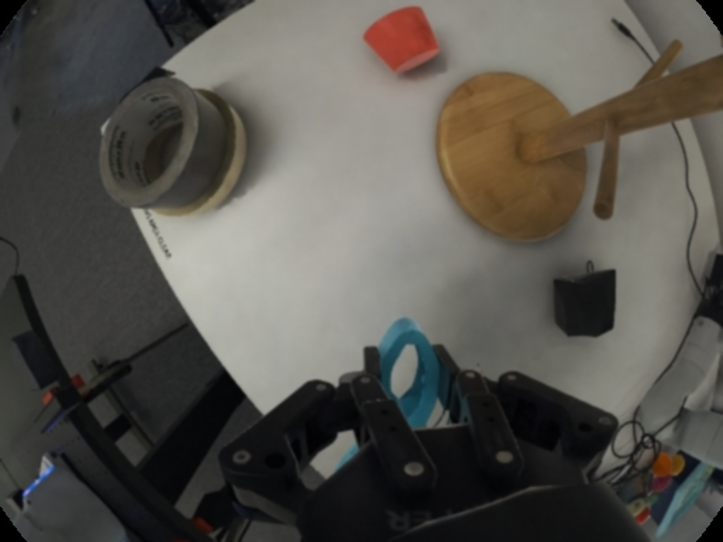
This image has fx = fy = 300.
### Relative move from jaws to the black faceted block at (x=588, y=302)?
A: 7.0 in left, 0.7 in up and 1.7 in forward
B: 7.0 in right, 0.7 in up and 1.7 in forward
B

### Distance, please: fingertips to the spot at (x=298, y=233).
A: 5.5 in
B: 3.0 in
A

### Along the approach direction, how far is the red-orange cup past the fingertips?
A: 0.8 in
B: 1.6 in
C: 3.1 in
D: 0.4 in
B

